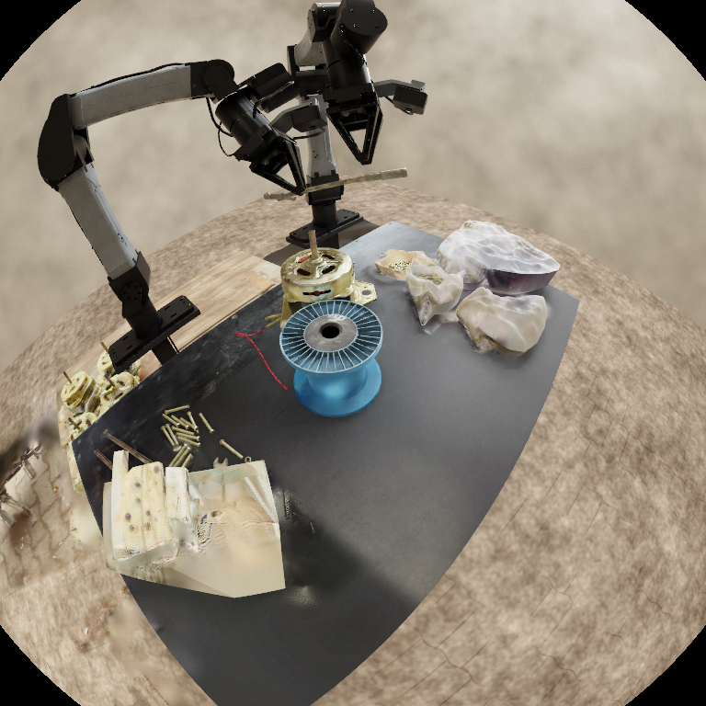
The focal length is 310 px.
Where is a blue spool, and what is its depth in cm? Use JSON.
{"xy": [325, 335], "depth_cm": 38.1}
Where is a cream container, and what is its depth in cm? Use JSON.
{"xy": [228, 518], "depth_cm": 26.7}
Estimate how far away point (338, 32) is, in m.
0.221
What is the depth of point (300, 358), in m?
0.343
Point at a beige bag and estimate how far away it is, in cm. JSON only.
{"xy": [493, 313], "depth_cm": 44.6}
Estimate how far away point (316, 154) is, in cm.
57.8
